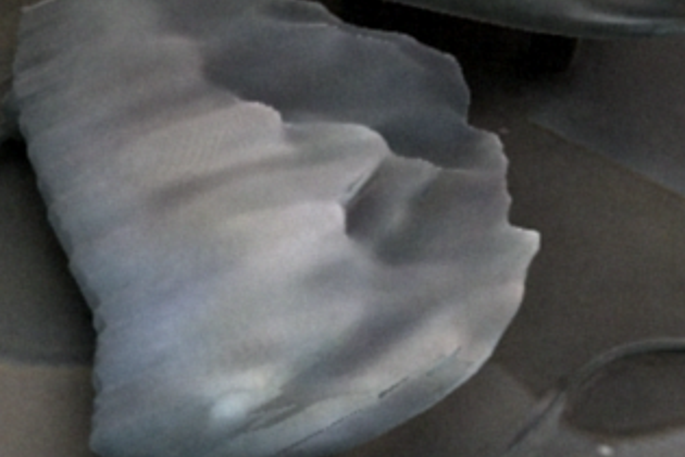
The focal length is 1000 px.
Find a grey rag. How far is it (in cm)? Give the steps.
Location: (246, 125)
Endpoints: (67, 252), (503, 154)
Apparent size = sqrt((503 - 67)**2 + (252 - 154)**2) = 447 px
Physical size ~ 9.7 cm
Distance from the camera = focal length * physical size / apparent size = 1000 * 9.7 / 447 = 21.7 cm
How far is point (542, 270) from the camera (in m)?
0.243
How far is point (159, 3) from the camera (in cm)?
25.5
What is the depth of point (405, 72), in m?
0.236
